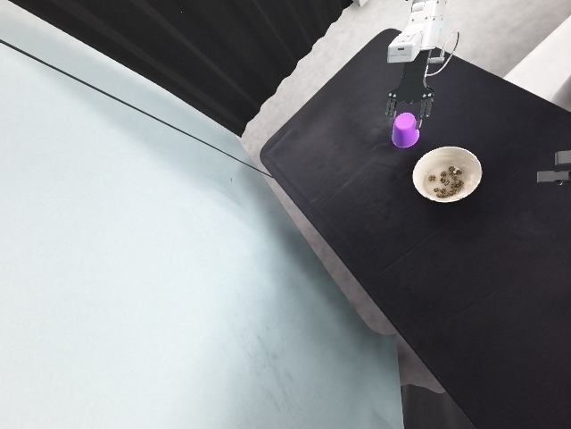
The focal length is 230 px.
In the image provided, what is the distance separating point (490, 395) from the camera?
0.497m

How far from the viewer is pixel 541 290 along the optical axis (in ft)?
1.578

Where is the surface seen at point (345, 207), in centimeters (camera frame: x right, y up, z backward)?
(18.6, 2.1, -71.0)

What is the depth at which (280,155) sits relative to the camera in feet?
2.819

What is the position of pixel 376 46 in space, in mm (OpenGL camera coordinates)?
(291, 535, -731)

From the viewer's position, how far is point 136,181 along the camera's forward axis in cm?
70.3

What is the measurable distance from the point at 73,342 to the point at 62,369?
0.038m

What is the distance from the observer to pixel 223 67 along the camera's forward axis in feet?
4.964

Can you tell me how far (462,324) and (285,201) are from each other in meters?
1.252

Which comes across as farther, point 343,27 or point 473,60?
point 343,27

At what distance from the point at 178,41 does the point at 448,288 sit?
1654 mm

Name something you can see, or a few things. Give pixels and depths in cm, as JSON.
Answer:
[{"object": "white bowl", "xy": [470, 180], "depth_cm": 53.8}, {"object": "purple cup", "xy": [404, 135], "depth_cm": 55.2}]

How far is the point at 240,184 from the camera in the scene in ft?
4.311

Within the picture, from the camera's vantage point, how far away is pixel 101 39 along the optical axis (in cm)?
104.6

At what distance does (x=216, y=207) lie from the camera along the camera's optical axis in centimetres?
94.9

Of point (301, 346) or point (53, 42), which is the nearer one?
point (301, 346)

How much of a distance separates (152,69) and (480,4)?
1.812 m

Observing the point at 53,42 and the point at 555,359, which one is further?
the point at 53,42
